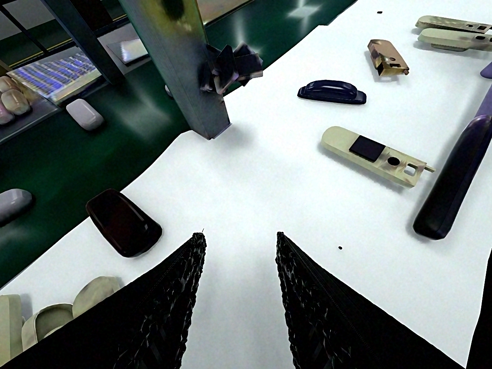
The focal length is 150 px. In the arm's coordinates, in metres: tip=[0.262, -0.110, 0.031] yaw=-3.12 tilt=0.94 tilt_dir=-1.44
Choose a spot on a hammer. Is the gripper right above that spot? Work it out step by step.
Hammer: pixel (471, 142)
Spot straight below the gripper: (249, 249)
Error right in the image ≈ 0.217 m
Error up in the image ≈ 0.092 m
Image right, in the arm's axes = (cos(yaw), sin(yaw)) = (cos(-3.12), sin(-3.12)) = (-1.000, -0.022)
Image up, in the arm's axes = (-sin(yaw), cos(yaw)) = (0.022, -1.000)
Move = error right × image right + error up × image up = 0.217 × (-1.000, -0.022) + 0.092 × (0.022, -1.000) = (-0.215, -0.097) m
Target = tip + move = (0.262, -0.110) + (-0.215, -0.097) = (0.047, -0.207) m
Distance to move = √((-0.215)² + (-0.097)²) = 0.236 m
Lined up (within 0.02 m)? 0.236 ≥ 0.02, so no
